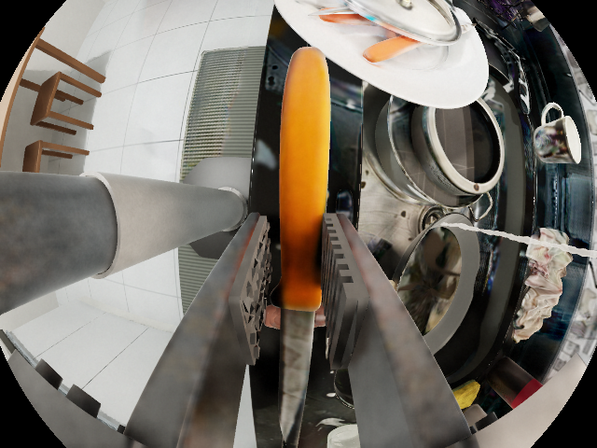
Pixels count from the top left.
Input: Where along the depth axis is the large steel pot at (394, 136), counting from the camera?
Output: 27.6cm.
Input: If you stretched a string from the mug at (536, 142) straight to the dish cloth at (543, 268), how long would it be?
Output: 20.0cm.
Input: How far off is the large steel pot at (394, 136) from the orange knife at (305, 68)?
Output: 25.6cm.
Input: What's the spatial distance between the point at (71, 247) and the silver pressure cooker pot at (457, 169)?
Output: 50.8cm.
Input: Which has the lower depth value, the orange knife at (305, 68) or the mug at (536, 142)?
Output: The orange knife.
